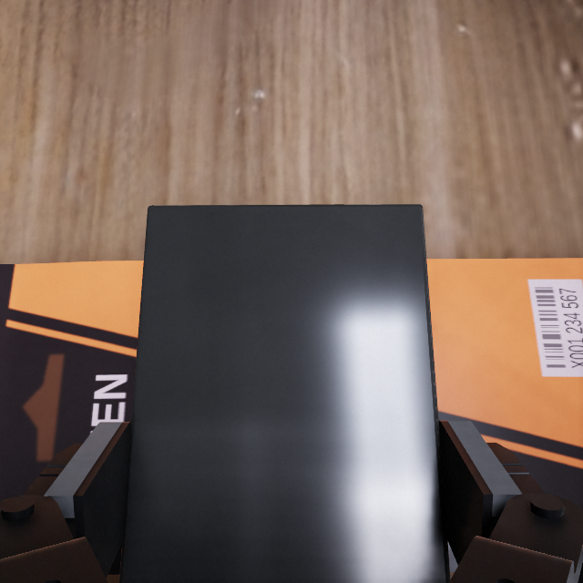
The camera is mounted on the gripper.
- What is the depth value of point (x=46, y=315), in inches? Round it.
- Around 8 inches
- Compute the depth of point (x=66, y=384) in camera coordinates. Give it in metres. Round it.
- Around 0.20 metres
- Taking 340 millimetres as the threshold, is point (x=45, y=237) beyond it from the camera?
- Nope
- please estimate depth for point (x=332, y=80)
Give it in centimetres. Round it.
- Around 24 centimetres
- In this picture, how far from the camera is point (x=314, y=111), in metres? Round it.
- Around 0.24 metres
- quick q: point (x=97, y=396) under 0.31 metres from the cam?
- Yep
